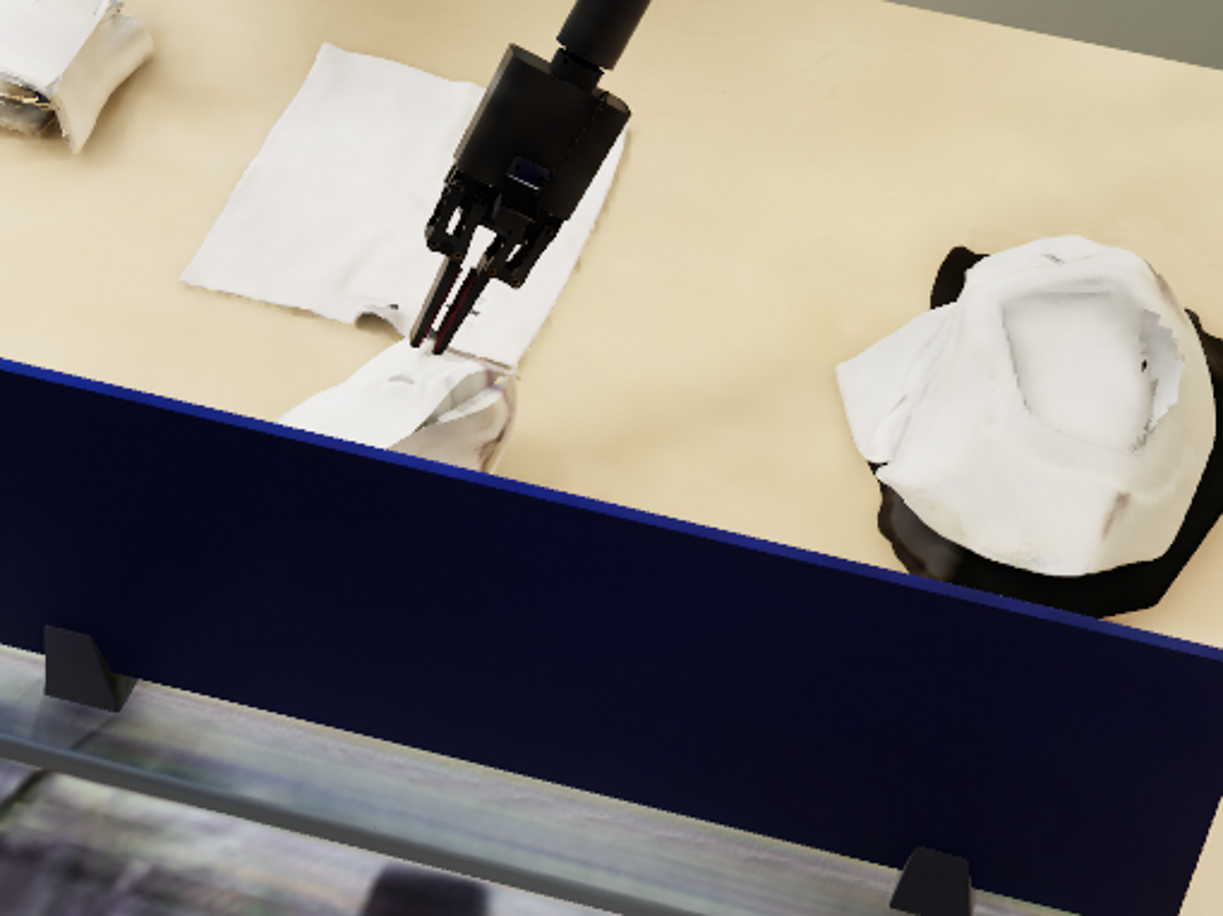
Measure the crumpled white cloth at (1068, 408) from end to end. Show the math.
True span ≈ 22.3 cm
Endpoints: (942, 349), (1202, 472)
Span in the image = √((1202 − 942)² + (472 − 349)²) = 288 px
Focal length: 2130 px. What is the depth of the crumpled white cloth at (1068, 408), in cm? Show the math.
Distance from the camera = focal length × true span / span in the image = 2130 × 22.3 / 288 = 164.9 cm
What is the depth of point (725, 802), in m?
1.37
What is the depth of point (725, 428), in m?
1.72
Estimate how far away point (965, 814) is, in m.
1.31
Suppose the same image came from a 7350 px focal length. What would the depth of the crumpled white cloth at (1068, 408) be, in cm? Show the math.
Distance from the camera = focal length × true span / span in the image = 7350 × 22.3 / 288 = 569.1 cm
